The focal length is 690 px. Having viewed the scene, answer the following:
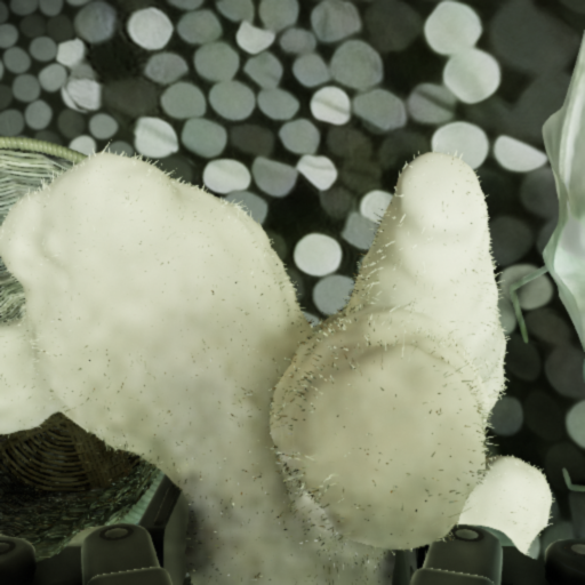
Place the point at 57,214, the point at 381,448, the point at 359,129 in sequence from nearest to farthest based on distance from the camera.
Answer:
the point at 381,448, the point at 57,214, the point at 359,129

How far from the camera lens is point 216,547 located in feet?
0.482

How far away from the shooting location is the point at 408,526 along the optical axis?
90 mm

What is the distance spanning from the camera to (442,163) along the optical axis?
0.109 metres

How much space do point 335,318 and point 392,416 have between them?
0.248ft

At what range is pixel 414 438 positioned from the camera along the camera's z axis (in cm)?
8.8

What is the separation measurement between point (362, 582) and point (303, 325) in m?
0.056

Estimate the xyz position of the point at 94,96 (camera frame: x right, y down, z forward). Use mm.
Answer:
(-198, -196, 691)

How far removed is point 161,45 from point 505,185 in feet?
1.235

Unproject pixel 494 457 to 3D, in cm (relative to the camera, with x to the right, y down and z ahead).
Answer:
(6.3, 5.2, 21.6)

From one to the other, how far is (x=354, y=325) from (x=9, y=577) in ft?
0.224

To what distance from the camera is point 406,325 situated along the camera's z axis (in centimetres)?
11.4

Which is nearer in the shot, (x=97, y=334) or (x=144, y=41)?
(x=97, y=334)

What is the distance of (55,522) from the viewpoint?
496 mm

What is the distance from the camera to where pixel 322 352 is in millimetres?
107

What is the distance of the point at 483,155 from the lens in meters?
0.702

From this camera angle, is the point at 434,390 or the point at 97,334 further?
the point at 97,334
